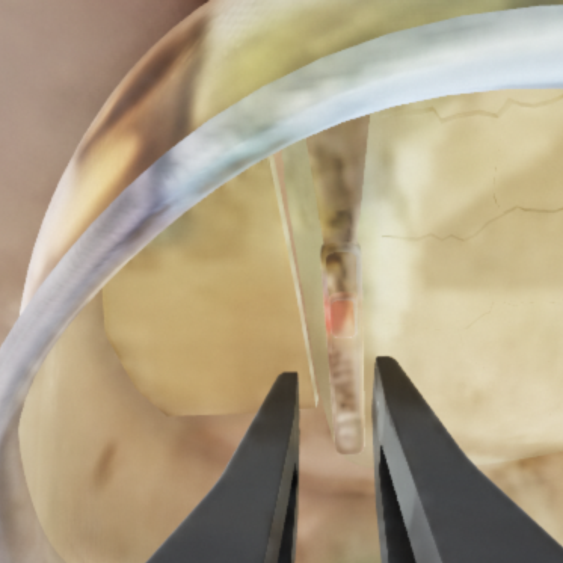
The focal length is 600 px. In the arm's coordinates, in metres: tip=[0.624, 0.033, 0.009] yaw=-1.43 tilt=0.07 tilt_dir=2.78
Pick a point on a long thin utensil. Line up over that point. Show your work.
Long thin utensil: pixel (343, 166)
Going straight down, the gripper lands at: (337, 303)
Offset right in the picture ≈ 0.000 m
Offset up in the picture ≈ 0.031 m
Picture right, in the arm's axes = (cos(yaw), sin(yaw)) = (cos(-1.43), sin(-1.43)) = (0.140, -0.990)
Picture up, in the arm's axes = (-sin(yaw), cos(yaw)) = (0.990, 0.140)
Move = offset right × picture right + offset up × picture up = 0.000 × (0.140, -0.990) + 0.031 × (0.990, 0.140) = (0.031, 0.004) m
Goal = tip + move = (0.624, 0.033) + (0.031, 0.004) = (0.655, 0.037) m
Length of the move = √(0.031² + 0.004²) = 0.031 m
Lined up to begin with (within 0.02 m)? 0.031 ≥ 0.02, so no
